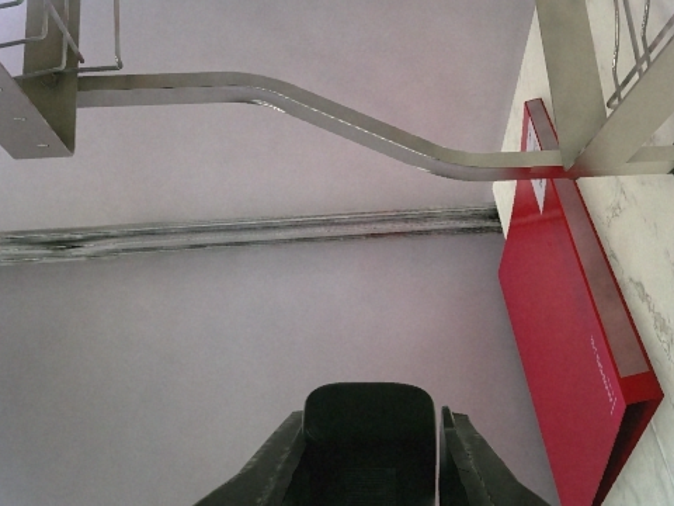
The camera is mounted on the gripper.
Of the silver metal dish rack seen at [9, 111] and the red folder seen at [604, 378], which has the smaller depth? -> the silver metal dish rack
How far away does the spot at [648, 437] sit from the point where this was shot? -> 50.8 cm
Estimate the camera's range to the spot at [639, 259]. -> 50.3 cm
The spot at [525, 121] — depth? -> 68.9 cm
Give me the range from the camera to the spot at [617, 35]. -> 39.4 cm
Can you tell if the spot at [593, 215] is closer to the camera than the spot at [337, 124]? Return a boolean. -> false
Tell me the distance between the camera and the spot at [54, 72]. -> 40.1 cm
